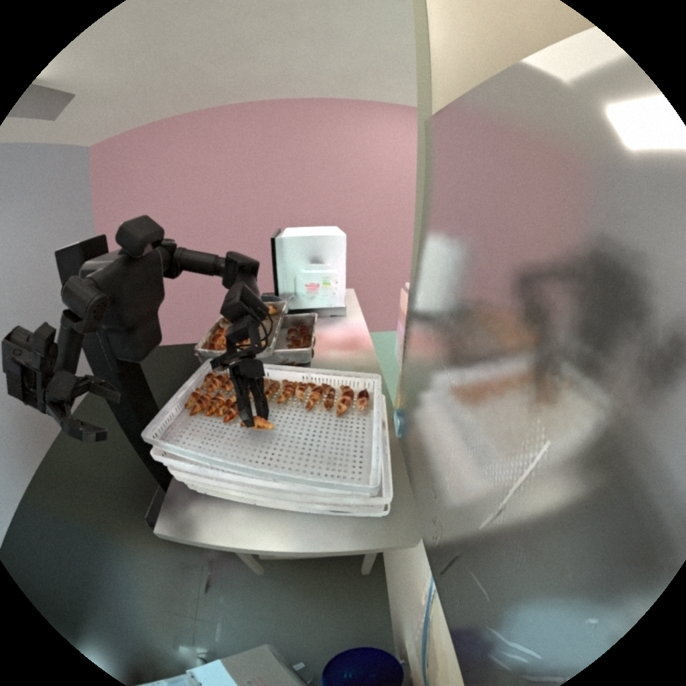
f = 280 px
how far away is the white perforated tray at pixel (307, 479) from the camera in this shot I'd estimate 516 mm.
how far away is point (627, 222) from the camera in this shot It's about 128 mm away.
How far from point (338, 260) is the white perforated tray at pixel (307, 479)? roughly 1357 mm
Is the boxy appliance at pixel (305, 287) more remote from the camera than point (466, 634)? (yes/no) Yes
